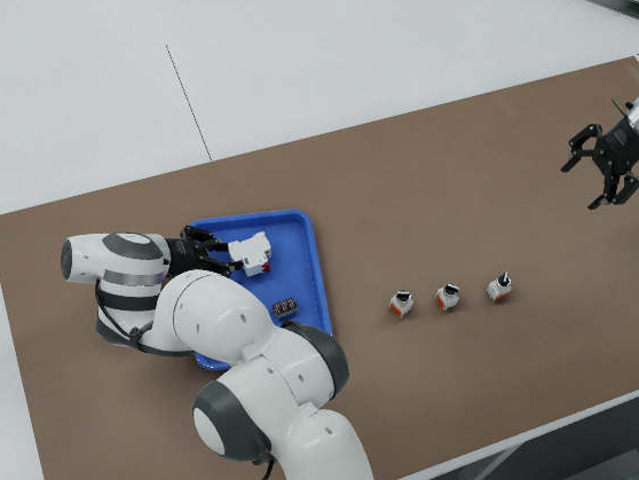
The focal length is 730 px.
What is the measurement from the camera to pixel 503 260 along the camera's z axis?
5.086 ft

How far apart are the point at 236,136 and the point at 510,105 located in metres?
0.66

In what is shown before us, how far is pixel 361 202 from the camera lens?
1608mm

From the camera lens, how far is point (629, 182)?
49.46 inches

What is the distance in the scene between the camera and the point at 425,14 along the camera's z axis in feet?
6.27

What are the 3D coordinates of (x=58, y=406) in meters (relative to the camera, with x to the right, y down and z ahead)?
(-0.476, 0.304, 1.355)

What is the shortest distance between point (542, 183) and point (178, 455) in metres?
0.98

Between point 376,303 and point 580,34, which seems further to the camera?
point 580,34

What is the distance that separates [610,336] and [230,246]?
0.80 m

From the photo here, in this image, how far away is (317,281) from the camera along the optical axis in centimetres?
147.4

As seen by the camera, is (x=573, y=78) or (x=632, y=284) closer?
(x=632, y=284)

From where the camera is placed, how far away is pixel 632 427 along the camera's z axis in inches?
84.52

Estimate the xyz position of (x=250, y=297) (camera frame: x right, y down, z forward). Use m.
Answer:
(-0.091, 0.076, 0.968)

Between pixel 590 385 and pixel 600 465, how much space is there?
0.80 meters

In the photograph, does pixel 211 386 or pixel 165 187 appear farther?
pixel 165 187

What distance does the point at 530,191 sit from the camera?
1.64 m

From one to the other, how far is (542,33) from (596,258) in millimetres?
667

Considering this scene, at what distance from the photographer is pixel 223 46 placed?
181.9 centimetres

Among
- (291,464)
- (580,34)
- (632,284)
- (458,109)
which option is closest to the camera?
(291,464)

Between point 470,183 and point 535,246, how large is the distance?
205 millimetres

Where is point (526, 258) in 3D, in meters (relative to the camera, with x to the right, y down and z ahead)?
(0.445, 0.039, 1.556)

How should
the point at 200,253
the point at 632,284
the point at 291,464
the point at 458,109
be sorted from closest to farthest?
the point at 291,464
the point at 200,253
the point at 632,284
the point at 458,109

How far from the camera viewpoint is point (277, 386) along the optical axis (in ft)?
3.01
